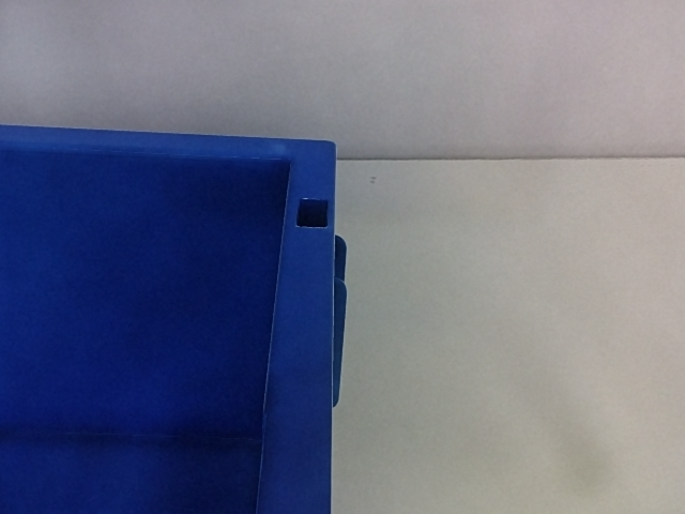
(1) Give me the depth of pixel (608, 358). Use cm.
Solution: About 31.8 cm
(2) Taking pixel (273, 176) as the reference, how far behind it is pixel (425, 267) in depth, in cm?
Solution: About 15.3 cm
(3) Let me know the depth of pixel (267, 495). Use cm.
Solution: About 11.9 cm
